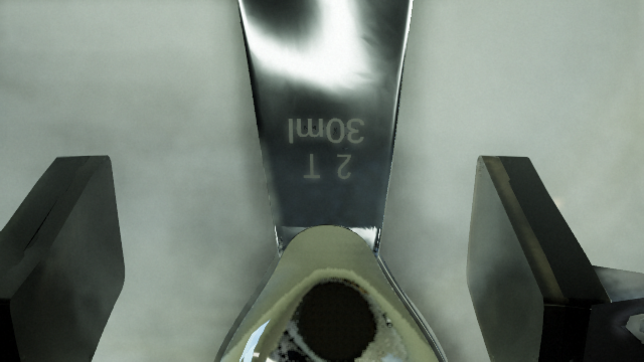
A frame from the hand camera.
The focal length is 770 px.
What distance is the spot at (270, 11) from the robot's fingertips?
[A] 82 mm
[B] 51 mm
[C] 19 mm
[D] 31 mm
[D] 31 mm
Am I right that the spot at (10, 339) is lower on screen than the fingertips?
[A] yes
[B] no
[A] yes
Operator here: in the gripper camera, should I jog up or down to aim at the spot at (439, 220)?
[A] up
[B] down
[B] down
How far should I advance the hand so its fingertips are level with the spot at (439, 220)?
31 mm
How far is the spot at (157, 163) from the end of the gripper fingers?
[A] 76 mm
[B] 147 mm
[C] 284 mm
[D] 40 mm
[D] 40 mm
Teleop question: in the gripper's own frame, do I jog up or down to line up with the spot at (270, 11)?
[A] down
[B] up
[B] up
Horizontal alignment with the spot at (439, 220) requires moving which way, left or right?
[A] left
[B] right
[B] right
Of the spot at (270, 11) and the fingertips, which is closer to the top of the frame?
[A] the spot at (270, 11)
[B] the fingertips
[A] the spot at (270, 11)
